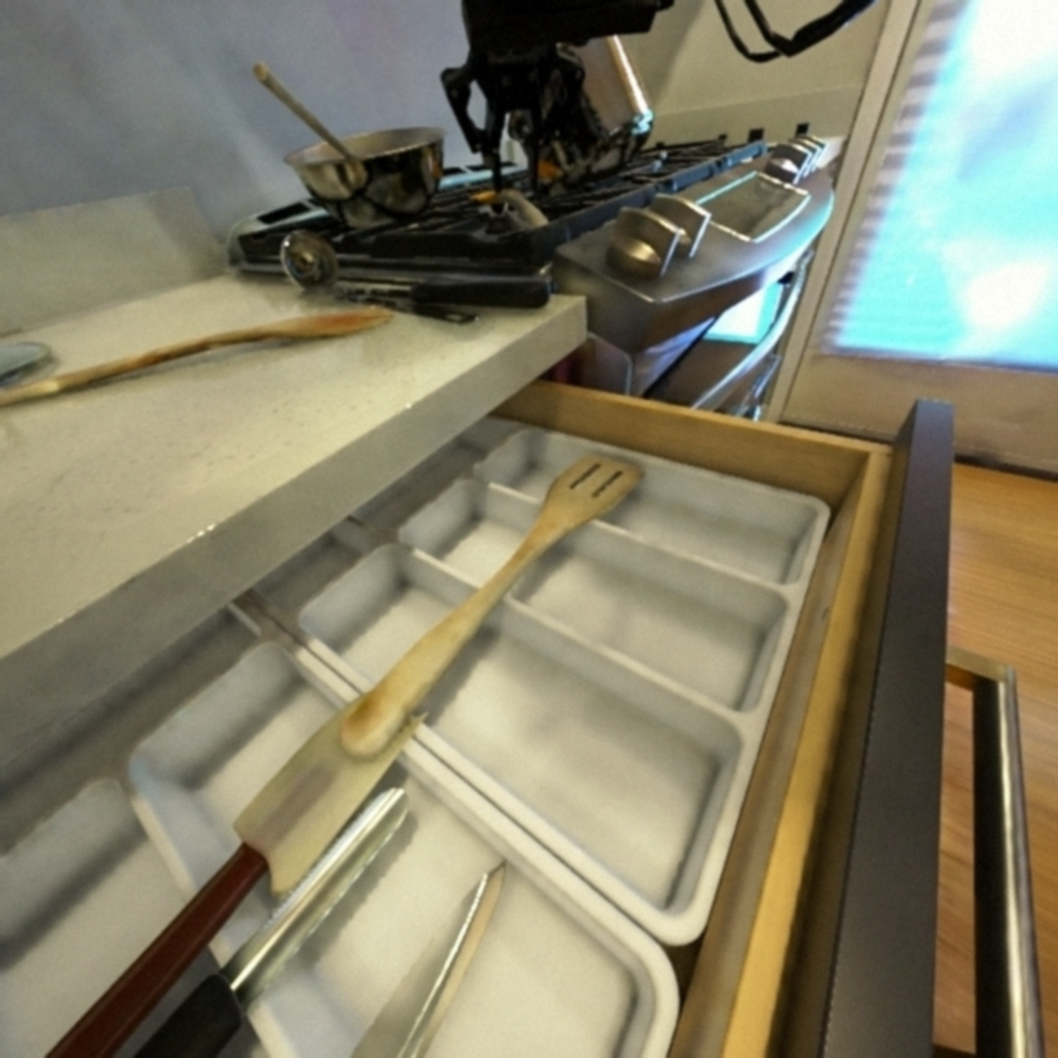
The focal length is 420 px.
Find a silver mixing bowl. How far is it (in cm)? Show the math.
Location: (390, 190)
Opposite edges: (307, 191), (442, 166)
Span in the image = √((442 − 307)² + (191 − 166)²) = 137 px
Actual span ≈ 16.0 cm
Distance from the camera = focal length × actual span / span in the image = 420 × 16.0 / 137 = 49.1 cm
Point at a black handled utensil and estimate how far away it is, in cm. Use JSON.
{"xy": [222, 1014], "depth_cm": 14.3}
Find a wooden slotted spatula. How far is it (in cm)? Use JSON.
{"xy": [579, 505], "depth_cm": 32.1}
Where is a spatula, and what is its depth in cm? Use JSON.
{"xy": [323, 777], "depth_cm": 20.1}
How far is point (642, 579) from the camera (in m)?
0.318
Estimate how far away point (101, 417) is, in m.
0.284
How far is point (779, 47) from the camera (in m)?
0.279
